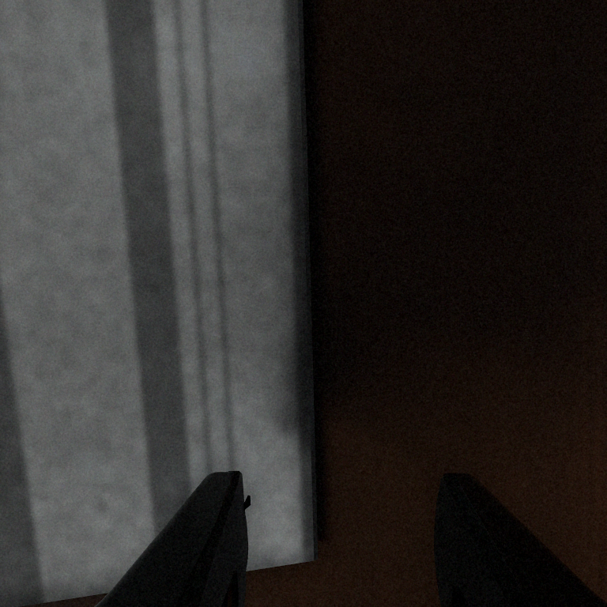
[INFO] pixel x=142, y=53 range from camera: 9.5 cm
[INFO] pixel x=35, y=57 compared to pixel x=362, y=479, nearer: pixel x=35, y=57
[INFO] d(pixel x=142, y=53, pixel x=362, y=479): 8.3 cm
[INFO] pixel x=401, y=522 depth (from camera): 12.9 cm
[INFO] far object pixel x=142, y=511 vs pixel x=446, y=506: pixel x=142, y=511
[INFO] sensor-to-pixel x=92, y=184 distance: 9.8 cm
